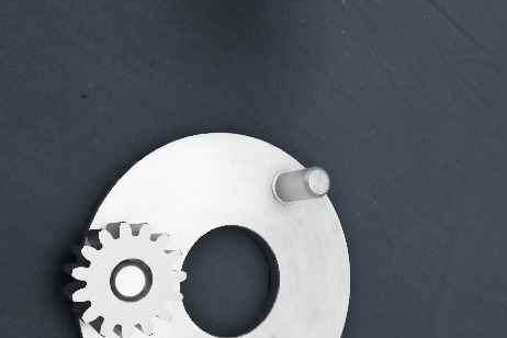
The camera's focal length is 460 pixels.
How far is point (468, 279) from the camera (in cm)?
28.9
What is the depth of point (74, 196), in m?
0.192
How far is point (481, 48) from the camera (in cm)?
31.3
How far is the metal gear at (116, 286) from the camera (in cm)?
15.7
